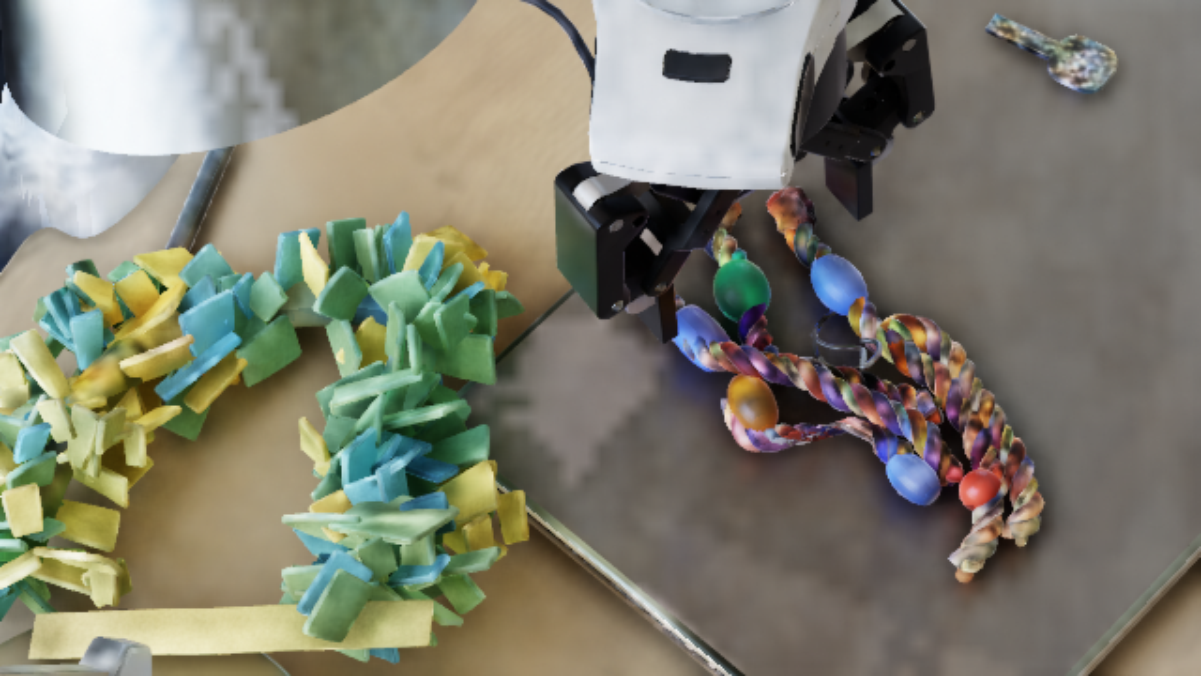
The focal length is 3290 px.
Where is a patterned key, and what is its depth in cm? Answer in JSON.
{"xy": [1074, 57], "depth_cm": 129.3}
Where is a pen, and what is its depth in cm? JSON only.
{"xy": [188, 215], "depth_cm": 129.8}
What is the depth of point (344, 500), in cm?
116.5
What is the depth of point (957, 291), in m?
1.245
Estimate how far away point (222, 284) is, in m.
1.244
